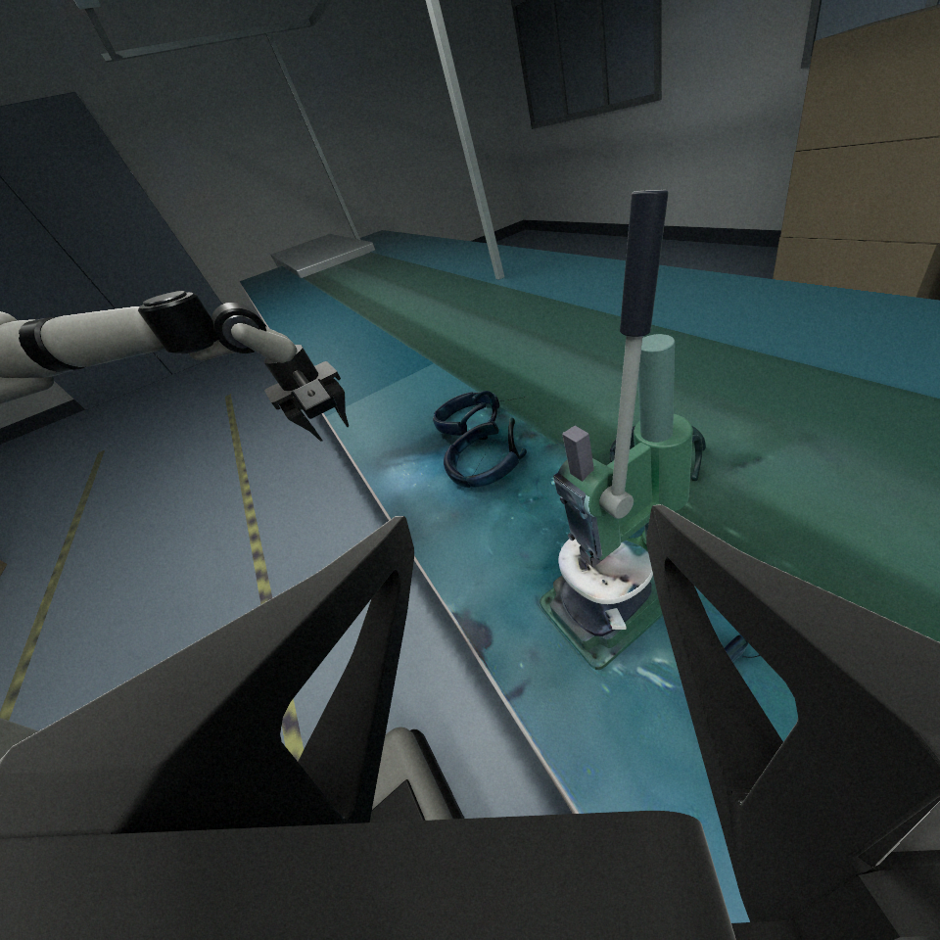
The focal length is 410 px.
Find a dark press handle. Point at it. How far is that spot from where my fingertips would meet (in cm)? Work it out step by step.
Where the fingertips would meet: at (529, 529), depth ~ 11.6 cm
Dark press handle: at (635, 280), depth ~ 27.1 cm
Ahead = object depth - fingertip depth = 27.1 - 11.6 = 15.5 cm
Right of the fingertips ~ 7.1 cm
Down from the fingertips ~ -14.1 cm
Straight-line distance = sqrt(ahead**2 + right**2 + down**2) = sqrt(15.5**2 + 7.1**2 + (-14.1)**2) = 22.1 cm
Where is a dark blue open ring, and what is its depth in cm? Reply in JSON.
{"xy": [493, 430], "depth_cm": 85.9}
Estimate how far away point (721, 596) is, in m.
0.076
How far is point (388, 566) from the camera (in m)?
0.097
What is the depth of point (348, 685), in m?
0.091
